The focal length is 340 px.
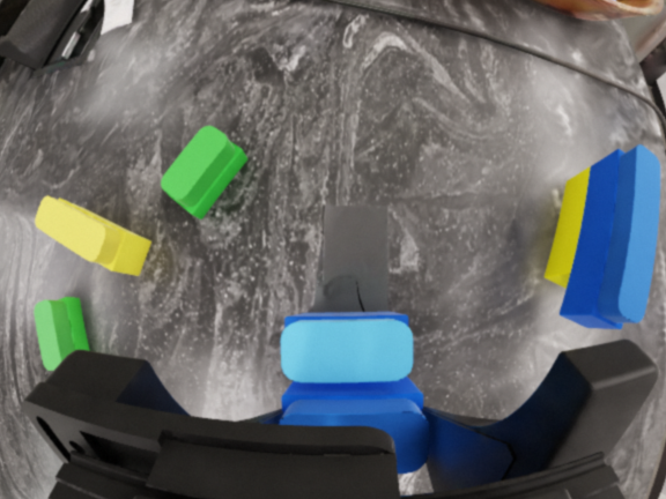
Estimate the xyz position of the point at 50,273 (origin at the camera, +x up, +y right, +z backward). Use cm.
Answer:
(-2.4, -28.4, -26.0)

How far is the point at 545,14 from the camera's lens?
0.948 ft

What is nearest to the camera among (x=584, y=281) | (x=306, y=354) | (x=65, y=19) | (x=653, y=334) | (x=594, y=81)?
(x=306, y=354)

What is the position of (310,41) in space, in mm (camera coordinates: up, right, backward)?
(201, -23, -286)

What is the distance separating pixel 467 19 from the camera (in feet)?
0.942

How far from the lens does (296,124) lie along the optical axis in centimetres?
27.1

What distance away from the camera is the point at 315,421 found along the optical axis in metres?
0.119

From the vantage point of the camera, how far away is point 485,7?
290 mm

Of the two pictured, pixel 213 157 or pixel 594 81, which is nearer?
pixel 213 157

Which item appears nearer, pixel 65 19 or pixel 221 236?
pixel 221 236

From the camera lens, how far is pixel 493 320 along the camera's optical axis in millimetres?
238

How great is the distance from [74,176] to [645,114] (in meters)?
0.648

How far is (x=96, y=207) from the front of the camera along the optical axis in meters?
0.268

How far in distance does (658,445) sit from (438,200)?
373 millimetres

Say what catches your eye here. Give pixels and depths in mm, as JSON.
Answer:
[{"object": "short blue brick", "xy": [384, 339], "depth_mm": 147}, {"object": "blue stepped toy block", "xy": [612, 302], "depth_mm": 149}, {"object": "green toy block", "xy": [193, 179], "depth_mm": 225}]

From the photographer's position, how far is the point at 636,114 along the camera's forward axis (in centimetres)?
26.4

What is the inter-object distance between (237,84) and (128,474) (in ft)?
1.025

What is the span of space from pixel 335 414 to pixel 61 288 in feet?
0.980
